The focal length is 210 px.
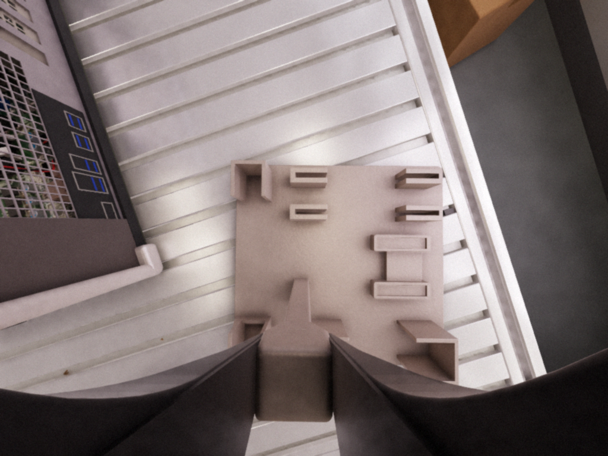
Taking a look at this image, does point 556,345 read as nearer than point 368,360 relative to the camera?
No

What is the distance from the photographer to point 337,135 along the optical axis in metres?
0.232

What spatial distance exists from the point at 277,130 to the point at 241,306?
0.192 m

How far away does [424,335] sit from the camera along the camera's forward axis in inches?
7.16

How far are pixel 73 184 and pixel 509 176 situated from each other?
1447 millimetres

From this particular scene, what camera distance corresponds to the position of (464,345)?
22.6 cm

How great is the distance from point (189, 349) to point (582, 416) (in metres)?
0.294

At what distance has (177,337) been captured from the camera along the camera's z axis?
242mm

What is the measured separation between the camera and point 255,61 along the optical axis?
0.225m

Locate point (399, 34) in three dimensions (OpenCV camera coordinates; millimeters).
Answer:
(103, -207, 221)

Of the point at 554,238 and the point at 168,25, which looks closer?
the point at 168,25

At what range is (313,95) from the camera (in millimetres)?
227

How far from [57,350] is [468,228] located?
1.583 ft

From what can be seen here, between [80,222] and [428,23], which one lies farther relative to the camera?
[428,23]

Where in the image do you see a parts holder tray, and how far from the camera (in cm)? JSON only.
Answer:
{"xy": [345, 252], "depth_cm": 21.6}

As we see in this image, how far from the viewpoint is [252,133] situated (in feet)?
0.744

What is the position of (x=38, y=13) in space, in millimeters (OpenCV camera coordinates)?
(-251, -203, 196)

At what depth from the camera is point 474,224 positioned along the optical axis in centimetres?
23.5
